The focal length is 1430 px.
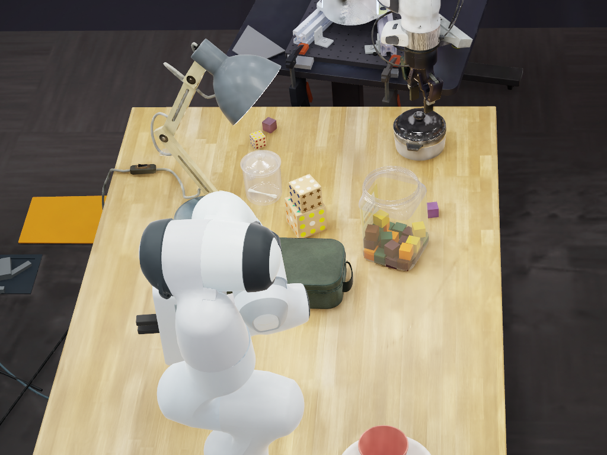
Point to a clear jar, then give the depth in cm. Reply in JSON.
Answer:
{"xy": [395, 189], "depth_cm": 310.9}

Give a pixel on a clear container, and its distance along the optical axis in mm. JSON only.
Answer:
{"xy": [255, 194], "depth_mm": 3259}

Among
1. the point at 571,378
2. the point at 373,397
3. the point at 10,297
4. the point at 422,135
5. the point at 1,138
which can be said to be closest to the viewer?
the point at 373,397

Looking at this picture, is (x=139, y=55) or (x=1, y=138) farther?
(x=139, y=55)

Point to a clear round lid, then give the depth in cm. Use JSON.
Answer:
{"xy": [261, 167], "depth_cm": 322.3}

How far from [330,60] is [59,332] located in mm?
1148

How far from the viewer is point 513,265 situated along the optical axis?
13.644ft

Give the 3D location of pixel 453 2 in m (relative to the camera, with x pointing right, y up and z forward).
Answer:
(0.399, 0.598, 3.791)

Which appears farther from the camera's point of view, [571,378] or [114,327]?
[571,378]

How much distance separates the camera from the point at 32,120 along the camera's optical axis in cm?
484.4

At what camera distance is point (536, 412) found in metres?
3.733

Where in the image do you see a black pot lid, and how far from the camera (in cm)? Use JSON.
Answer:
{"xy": [427, 126], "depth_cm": 334.4}

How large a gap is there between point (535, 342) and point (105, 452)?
154.8 cm

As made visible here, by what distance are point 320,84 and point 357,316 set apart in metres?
2.016

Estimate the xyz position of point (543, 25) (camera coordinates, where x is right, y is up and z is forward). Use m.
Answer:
(0.852, 0.719, 5.077)

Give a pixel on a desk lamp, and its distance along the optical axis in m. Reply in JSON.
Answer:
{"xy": [231, 77], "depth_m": 2.861}

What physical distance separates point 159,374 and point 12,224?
1678 millimetres

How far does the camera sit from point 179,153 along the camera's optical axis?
313.2cm

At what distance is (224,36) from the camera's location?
515.4 centimetres

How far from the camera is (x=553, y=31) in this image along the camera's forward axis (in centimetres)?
504.5

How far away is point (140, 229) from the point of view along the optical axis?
3.251 metres

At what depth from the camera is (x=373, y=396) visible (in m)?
2.827
